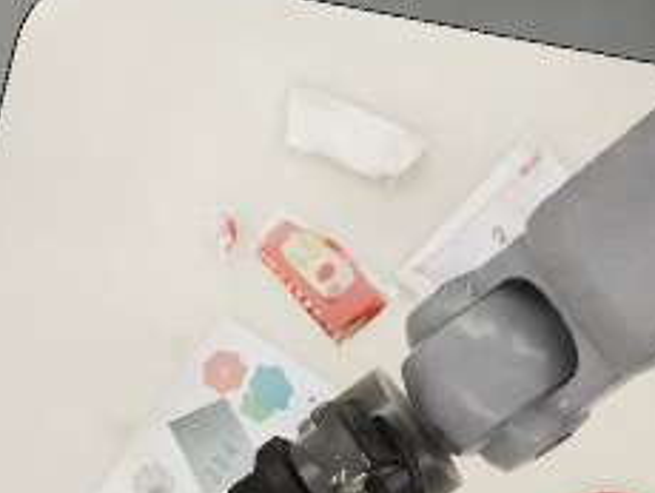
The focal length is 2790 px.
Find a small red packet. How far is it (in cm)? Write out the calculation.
Location: (283, 243)
Edges: (269, 219), (371, 321)
Size in pixels = √((371 − 269)² + (321 − 219)²) = 144 px
True size ≈ 8.8 cm
Distance = focal length × true size / size in pixels = 2790 × 8.8 / 144 = 170.5 cm
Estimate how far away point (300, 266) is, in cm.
167.6
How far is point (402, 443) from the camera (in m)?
1.384
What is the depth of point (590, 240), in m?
1.331
